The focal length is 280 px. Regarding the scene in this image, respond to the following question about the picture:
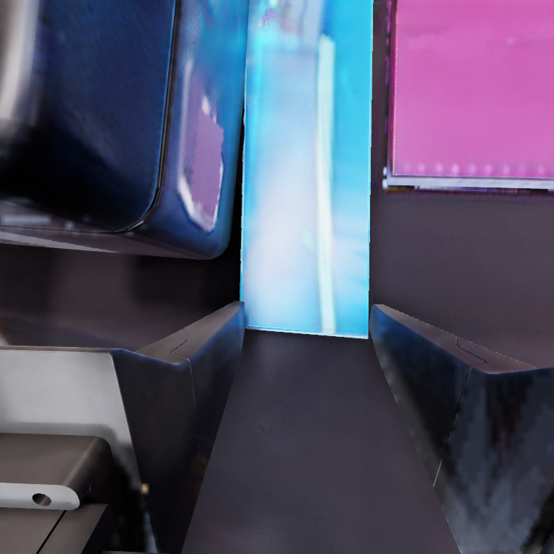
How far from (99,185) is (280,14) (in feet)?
0.41

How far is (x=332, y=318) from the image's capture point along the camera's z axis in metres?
0.11

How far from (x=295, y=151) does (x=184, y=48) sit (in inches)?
2.28

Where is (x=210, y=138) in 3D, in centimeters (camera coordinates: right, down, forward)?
(-2.1, -4.3, 8.5)

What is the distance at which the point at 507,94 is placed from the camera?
0.11 meters

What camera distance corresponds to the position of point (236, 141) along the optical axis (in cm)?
11.6

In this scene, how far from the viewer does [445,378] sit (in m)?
0.07

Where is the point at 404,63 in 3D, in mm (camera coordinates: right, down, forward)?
(51, -85, 110)

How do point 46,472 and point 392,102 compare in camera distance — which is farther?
point 392,102

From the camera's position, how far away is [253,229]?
0.365 feet

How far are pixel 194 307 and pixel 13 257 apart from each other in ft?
0.30

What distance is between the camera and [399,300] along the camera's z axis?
4.47 inches

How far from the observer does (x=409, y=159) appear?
0.11 metres

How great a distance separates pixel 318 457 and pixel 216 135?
0.13 meters

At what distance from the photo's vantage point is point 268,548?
0.375 ft

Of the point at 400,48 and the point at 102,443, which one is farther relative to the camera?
the point at 400,48
